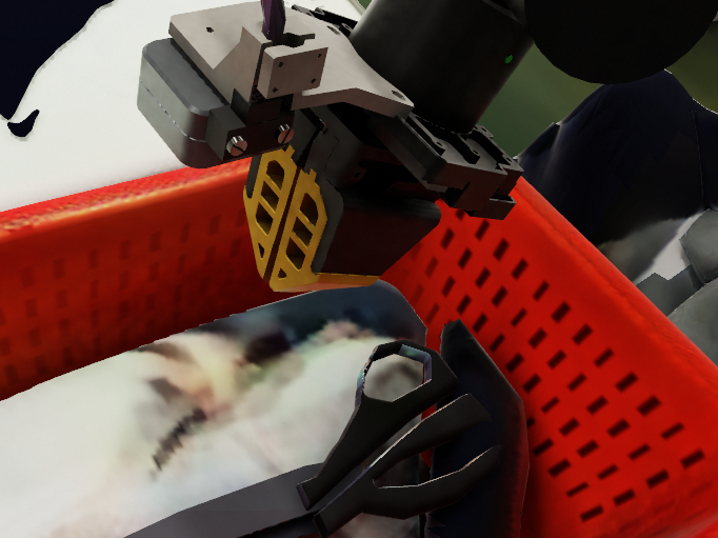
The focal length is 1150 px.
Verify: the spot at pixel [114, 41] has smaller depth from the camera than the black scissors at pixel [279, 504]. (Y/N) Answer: N.
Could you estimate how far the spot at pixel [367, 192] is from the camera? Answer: 42 cm.
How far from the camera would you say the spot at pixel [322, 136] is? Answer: 41 cm.
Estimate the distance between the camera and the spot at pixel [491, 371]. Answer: 60 cm.
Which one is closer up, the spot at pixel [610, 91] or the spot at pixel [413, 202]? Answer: The spot at pixel [413, 202].
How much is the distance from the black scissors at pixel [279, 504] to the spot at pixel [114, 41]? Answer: 26 cm.
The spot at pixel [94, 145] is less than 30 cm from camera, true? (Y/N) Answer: N.
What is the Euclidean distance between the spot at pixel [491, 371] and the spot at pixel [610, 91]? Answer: 85 cm.
